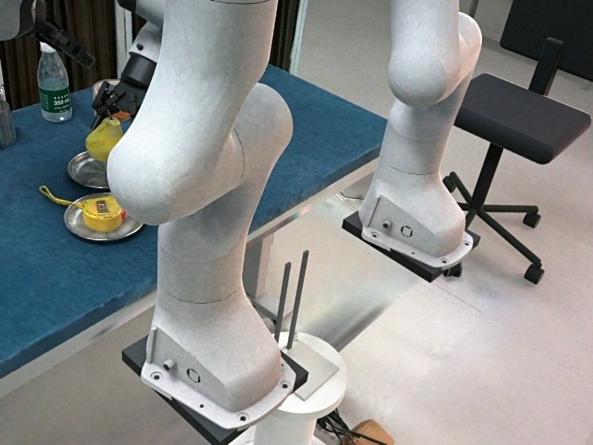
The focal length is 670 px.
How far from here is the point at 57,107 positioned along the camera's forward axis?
1424 millimetres

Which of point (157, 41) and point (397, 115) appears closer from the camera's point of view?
point (397, 115)

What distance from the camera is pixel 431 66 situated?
989mm

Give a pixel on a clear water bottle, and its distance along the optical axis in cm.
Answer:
(51, 84), 139.3 cm

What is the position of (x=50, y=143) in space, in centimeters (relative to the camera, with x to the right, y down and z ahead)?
(-50.4, -16.2, 138.1)

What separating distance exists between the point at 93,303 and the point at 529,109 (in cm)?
172.8

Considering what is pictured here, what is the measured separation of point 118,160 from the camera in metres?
0.683

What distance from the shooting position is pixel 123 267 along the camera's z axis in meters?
1.109

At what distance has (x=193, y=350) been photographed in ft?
2.832

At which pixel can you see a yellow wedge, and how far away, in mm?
(103, 208), 1170 mm

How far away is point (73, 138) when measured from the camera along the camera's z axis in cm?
140.8

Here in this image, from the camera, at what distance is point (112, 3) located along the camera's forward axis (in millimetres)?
1836

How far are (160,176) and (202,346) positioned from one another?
0.279 m

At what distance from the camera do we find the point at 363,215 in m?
1.259

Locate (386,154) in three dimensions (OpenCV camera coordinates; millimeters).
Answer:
(158, -119, 1183)

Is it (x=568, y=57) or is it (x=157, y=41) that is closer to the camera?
(x=157, y=41)

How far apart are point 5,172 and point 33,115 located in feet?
0.749

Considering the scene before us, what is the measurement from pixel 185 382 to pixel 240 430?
0.100 m

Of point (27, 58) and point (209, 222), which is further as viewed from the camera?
point (27, 58)
